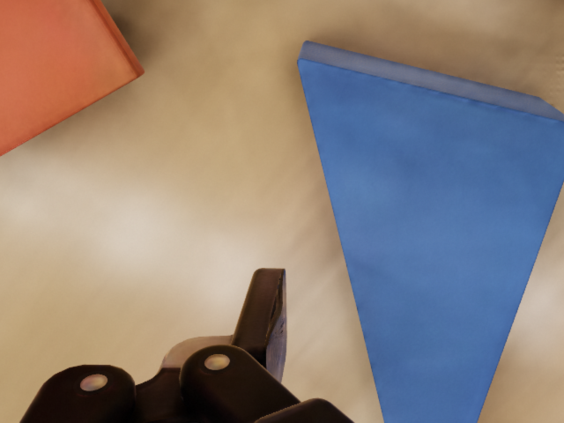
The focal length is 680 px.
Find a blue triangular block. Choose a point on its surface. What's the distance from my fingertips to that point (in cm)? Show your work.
Where the fingertips would meet: at (450, 287), depth ≈ 16.7 cm
Blue triangular block: at (416, 187), depth ≈ 17.6 cm
Forward = object depth - fingertip depth = 17.6 - 16.7 = 0.9 cm
Right of the fingertips ≈ -0.7 cm
Down from the fingertips ≈ -2.4 cm
Straight-line distance = sqrt(forward^2 + right^2 + down^2) = sqrt(0.9^2 + (-0.7)^2 + (-2.4)^2) = 2.7 cm
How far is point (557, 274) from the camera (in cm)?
22.4
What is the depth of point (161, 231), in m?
0.22
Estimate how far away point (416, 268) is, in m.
0.18
